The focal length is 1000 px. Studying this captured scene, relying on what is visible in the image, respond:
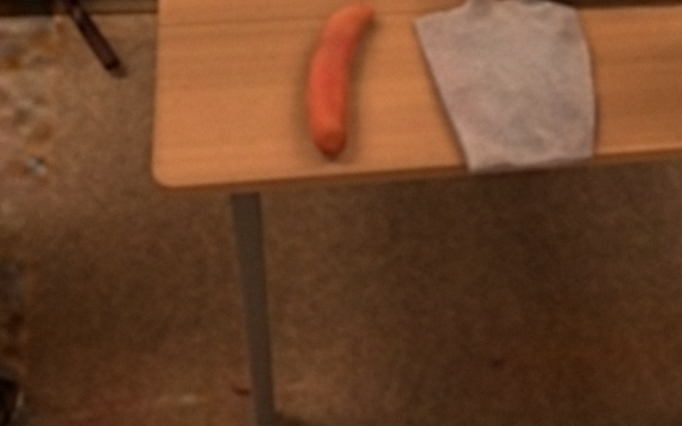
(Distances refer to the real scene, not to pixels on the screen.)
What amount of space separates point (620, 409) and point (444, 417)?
0.185 m

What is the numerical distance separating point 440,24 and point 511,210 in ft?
1.660

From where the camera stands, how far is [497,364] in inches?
41.95

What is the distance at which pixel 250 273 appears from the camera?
2.566 ft

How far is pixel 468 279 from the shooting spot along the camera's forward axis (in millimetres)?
1126

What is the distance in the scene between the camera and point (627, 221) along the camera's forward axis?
3.858ft

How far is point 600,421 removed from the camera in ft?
3.379

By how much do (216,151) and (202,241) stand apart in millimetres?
511

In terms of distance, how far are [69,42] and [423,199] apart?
0.514 meters

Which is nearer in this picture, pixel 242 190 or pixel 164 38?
pixel 242 190

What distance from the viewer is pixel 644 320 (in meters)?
1.099

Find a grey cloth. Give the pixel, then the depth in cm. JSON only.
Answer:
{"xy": [492, 101], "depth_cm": 66.9}

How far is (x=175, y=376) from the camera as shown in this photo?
3.454 ft

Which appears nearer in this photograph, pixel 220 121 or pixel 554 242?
pixel 220 121

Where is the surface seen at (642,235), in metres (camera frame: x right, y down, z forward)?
(0.355, 0.027, 1.164)

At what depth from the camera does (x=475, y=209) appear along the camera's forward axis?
1.181 m

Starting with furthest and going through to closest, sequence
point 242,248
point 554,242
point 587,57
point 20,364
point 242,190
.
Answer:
point 554,242 > point 20,364 > point 242,248 > point 587,57 > point 242,190

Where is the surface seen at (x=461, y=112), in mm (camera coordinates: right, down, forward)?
(80, -67, 660)
